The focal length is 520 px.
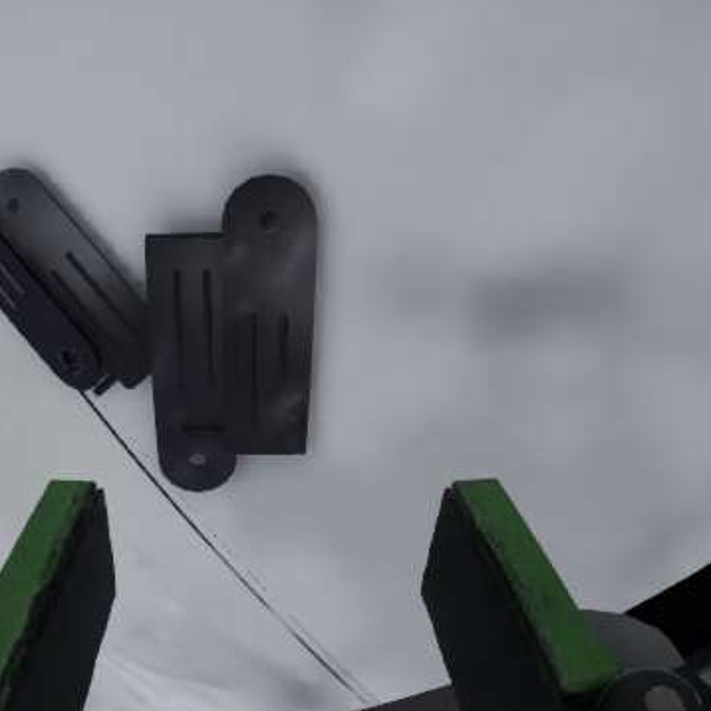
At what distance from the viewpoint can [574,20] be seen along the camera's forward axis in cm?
13.7

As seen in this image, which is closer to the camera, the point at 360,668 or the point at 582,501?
the point at 582,501

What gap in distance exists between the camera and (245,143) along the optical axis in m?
0.156

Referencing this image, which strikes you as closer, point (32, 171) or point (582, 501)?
point (32, 171)

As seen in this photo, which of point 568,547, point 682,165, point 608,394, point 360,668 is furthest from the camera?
point 360,668

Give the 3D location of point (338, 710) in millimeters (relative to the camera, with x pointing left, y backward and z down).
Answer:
(0, -255, 205)

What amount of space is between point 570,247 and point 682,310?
0.053 m

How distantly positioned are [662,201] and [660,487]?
0.375ft

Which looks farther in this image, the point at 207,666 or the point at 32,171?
the point at 207,666

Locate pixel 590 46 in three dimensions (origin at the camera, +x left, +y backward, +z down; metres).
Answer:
(-0.082, -0.139, -0.099)

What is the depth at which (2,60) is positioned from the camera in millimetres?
143

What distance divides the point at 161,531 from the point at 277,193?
0.156 metres

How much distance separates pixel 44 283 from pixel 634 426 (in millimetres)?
232

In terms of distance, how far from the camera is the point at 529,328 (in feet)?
0.568

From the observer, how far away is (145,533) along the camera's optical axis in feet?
0.702

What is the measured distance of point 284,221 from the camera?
15.7 centimetres

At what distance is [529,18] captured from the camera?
0.138 meters

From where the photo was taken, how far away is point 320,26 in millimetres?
142

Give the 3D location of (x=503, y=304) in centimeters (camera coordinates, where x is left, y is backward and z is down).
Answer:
(-5.0, -17.1, -1.7)

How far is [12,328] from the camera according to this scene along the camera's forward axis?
0.596 ft

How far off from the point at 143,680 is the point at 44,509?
28.8 cm

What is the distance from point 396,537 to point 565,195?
0.473 feet

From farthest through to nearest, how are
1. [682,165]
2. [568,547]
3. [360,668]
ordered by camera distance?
[360,668] > [568,547] > [682,165]
